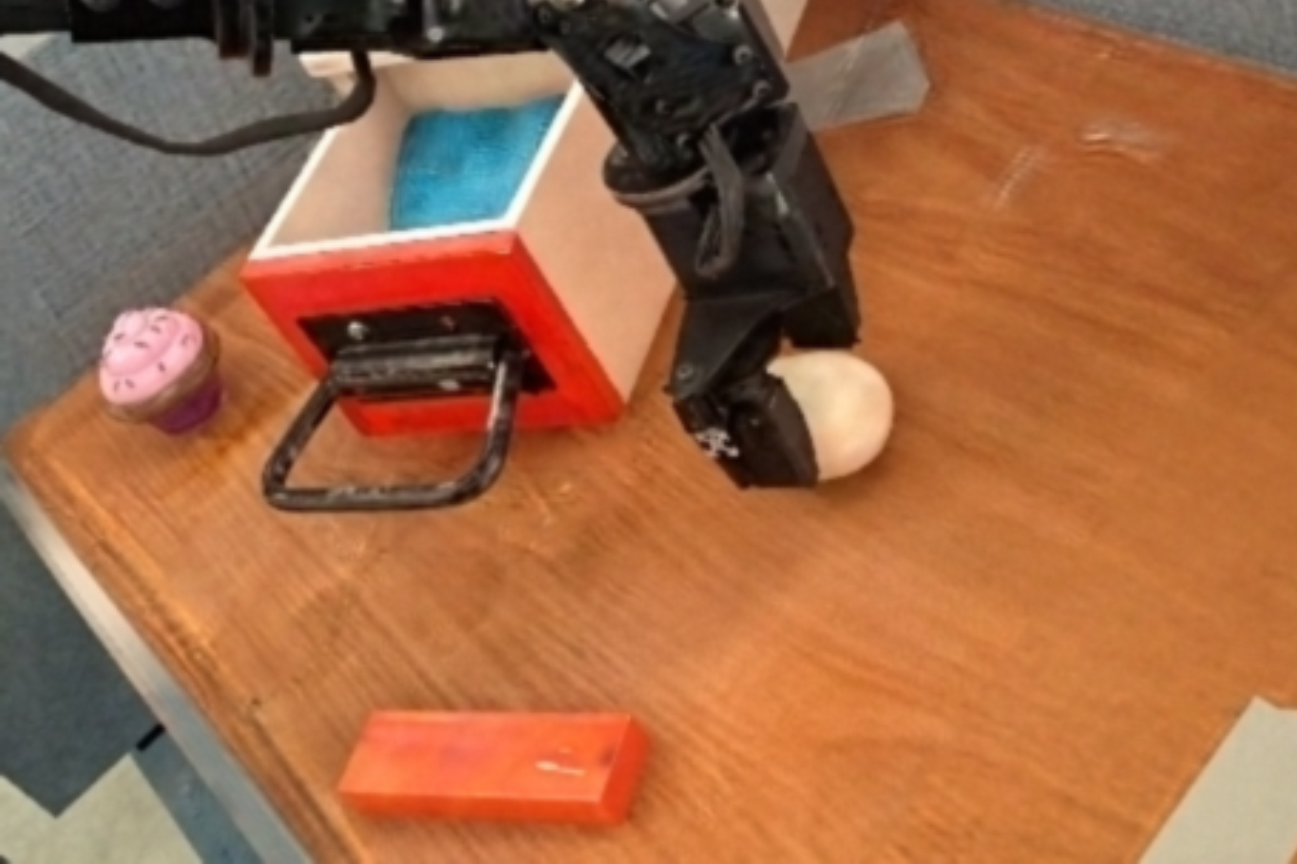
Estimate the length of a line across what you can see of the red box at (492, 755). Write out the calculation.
True size: about 3.1 cm
Opposite edges: (492, 821), (493, 712)
Apparent size = sqrt((493 - 492)^2 + (821 - 712)^2) = 109 px
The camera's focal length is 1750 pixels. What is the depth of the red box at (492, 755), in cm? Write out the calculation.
Distance from the camera = focal length * true size / apparent size = 1750 * 3.1 / 109 = 49.8 cm
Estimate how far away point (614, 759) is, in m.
0.483
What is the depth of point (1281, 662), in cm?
43.9
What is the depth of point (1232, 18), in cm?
60.5
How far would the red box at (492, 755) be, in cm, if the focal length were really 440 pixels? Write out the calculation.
Distance from the camera = focal length * true size / apparent size = 440 * 3.1 / 109 = 12.5 cm
